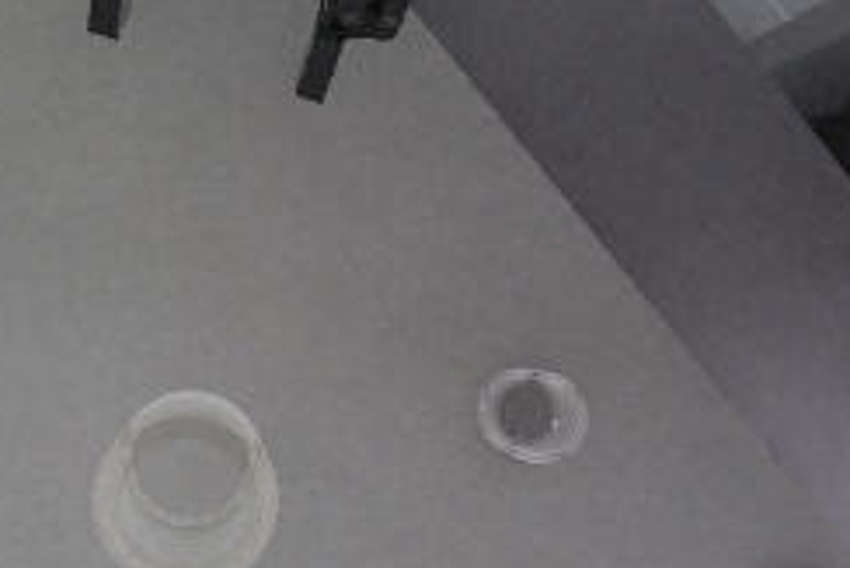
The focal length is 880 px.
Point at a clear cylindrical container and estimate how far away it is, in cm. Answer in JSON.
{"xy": [210, 507], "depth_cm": 25.4}
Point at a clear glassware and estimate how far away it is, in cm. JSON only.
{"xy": [520, 398], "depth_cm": 31.4}
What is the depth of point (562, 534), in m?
0.351
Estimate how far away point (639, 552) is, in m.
0.354
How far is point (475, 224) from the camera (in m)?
0.348
